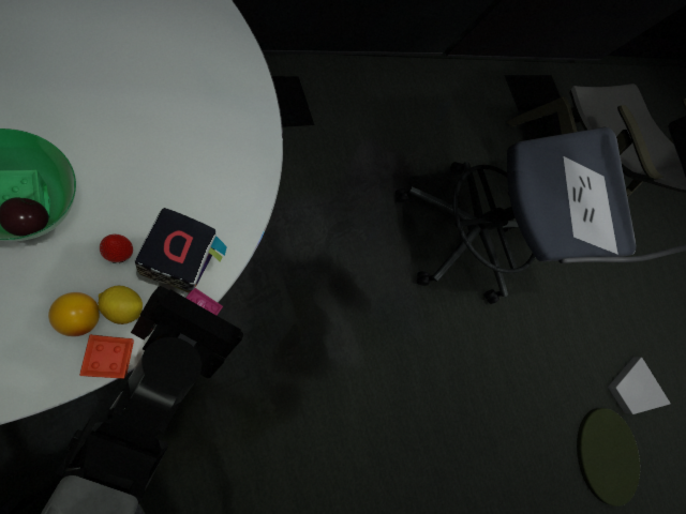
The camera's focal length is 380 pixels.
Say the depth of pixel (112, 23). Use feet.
2.2ft
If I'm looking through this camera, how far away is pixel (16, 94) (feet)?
1.8ft
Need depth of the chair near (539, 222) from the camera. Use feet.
4.3ft
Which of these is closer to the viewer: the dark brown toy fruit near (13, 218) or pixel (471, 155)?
The dark brown toy fruit near (13, 218)
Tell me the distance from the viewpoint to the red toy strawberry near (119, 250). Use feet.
1.8ft
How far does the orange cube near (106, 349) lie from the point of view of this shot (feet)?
1.6ft
